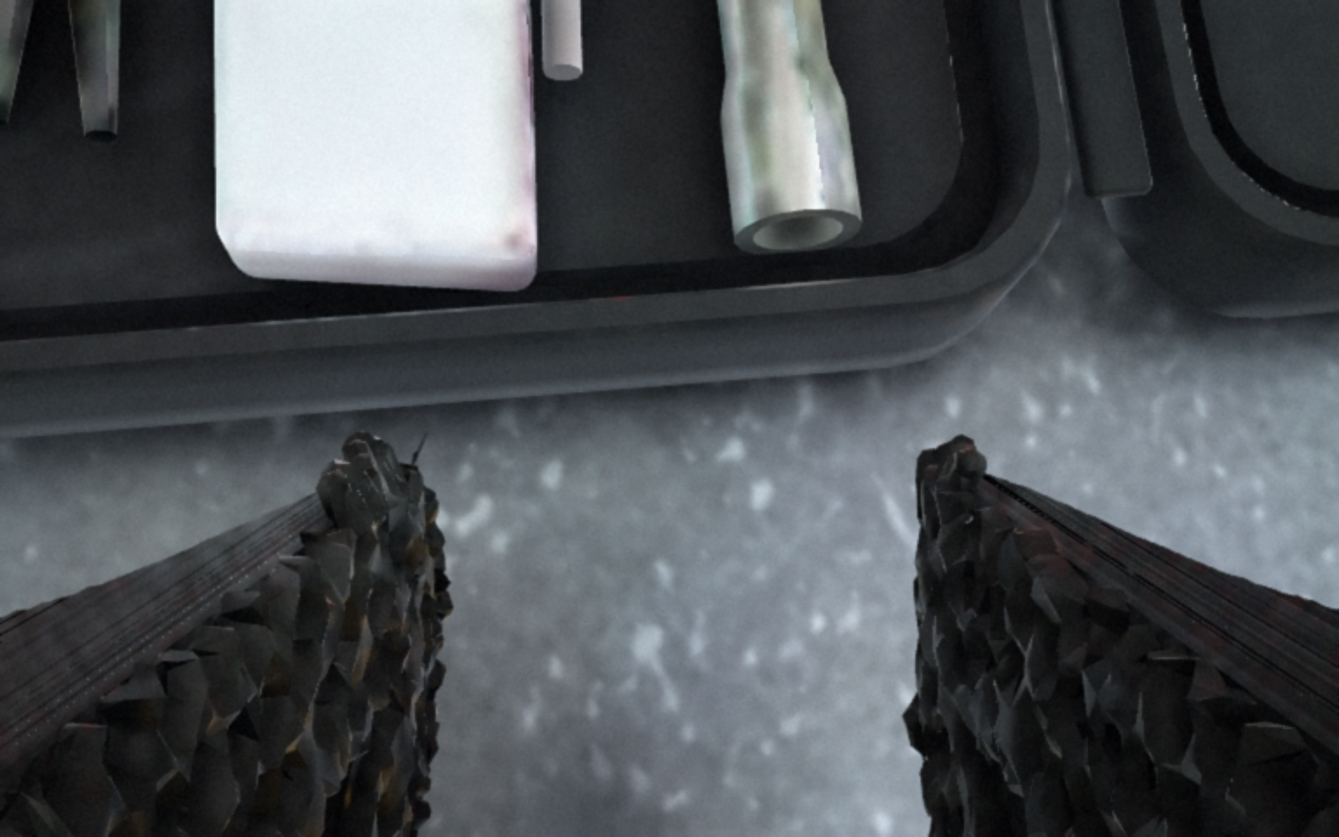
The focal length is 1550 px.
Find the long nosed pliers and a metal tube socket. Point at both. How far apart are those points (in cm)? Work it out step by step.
Long nosed pliers: pixel (96, 119), depth ≈ 18.0 cm
Metal tube socket: pixel (776, 70), depth ≈ 18.0 cm
Difference in the image plane ≈ 7.9 cm
Depth difference = 18.0 - 18.0 = 0.0 cm
Distance = √(difference in the image plane² + depth difference²) = √(7.9² + 0.0²) = 7.9 cm
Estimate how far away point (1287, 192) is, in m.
0.197
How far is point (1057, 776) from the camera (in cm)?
7.0
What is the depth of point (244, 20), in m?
0.178
